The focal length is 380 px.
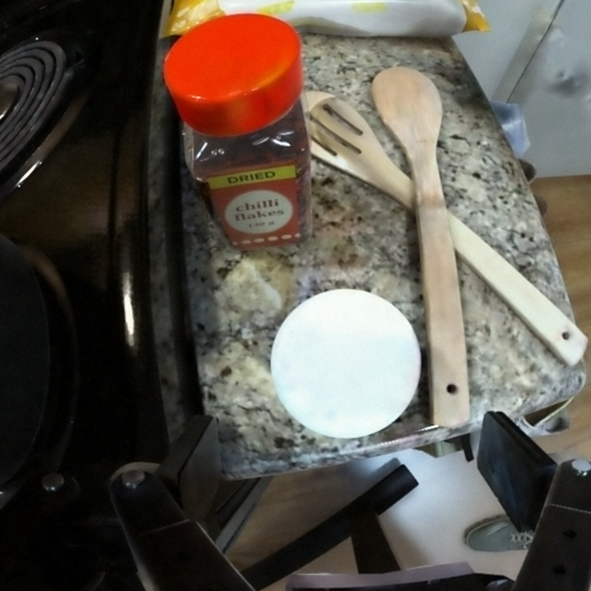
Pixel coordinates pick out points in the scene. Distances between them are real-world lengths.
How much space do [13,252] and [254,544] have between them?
1086mm

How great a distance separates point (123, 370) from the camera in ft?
0.61

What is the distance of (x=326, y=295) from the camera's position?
16.8 centimetres

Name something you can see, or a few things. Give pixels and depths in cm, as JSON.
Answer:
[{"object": "wooden spoon", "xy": [444, 339], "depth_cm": 22.5}, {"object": "stove burner coil", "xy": [18, 105], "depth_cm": 24.3}]

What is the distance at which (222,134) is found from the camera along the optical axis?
0.463 ft

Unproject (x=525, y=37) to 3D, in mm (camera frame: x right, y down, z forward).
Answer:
(458, -530, 557)

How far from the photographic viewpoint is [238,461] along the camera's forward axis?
0.753 ft

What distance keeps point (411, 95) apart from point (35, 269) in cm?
30.9

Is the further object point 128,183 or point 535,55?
point 535,55

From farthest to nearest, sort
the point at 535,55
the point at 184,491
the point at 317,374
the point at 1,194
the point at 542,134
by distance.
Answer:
the point at 542,134
the point at 535,55
the point at 1,194
the point at 317,374
the point at 184,491

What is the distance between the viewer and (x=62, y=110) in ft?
0.97

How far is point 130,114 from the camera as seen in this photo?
231 mm

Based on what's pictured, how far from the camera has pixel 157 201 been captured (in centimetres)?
23.2

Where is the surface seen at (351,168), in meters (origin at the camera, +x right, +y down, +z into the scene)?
(0.040, -0.092, 0.266)

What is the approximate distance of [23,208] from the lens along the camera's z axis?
22.7 centimetres

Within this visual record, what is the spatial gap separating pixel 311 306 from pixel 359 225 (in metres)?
0.12

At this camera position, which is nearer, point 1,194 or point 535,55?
point 1,194

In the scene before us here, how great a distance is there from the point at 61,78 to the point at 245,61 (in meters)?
0.24
